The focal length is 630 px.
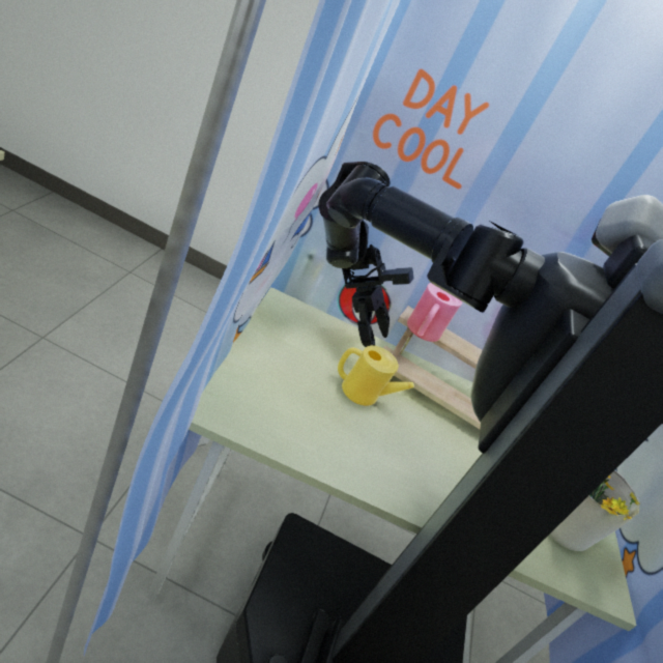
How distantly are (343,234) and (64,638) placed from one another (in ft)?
3.052

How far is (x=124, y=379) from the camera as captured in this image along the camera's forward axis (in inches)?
90.71

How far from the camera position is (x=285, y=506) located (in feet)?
7.053

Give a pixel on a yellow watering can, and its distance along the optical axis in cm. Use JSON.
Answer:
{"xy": [375, 378], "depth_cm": 147.7}

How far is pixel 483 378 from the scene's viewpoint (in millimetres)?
1148

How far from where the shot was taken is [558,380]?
0.922 metres

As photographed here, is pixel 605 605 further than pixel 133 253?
No

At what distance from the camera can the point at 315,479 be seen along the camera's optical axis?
1.289 m

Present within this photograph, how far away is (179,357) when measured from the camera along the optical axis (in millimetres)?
2507

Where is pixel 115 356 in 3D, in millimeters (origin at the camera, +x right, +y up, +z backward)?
(-818, -96, -2374)

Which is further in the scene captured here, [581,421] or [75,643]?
[75,643]

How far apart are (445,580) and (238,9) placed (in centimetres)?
101.6

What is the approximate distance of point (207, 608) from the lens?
5.802 feet

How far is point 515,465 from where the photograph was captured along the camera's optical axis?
3.247 ft

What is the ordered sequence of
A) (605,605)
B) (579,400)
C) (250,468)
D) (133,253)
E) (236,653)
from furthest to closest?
(133,253) > (250,468) > (236,653) > (605,605) > (579,400)

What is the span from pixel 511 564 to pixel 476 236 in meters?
0.572

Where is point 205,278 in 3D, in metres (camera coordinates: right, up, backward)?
(-0.603, 0.255, -3.000)

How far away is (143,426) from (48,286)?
0.790 metres
